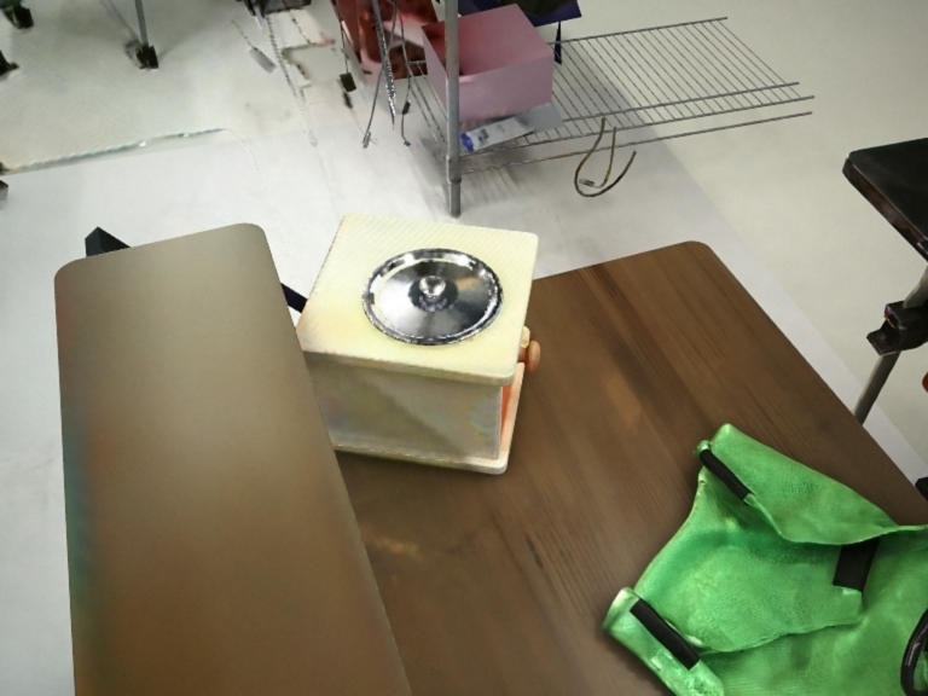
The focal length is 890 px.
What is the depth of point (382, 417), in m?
0.637
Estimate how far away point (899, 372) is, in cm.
168.7
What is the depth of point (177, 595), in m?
0.449
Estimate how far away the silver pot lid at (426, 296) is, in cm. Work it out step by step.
Actual span ≈ 9.9 cm
Endpoints: (361, 296), (503, 296)
Apparent span = 503 - 361 = 142 px
Depth = focal length × actual span / apparent span = 890 × 9.9 / 142 = 62.0 cm
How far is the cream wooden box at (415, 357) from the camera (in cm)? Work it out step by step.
Actual span ≈ 18.0 cm
Endpoints: (402, 461), (432, 222)
Apparent span = √((432 - 402)² + (461 - 222)²) = 241 px
Depth = focal length × actual span / apparent span = 890 × 18.0 / 241 = 66.5 cm
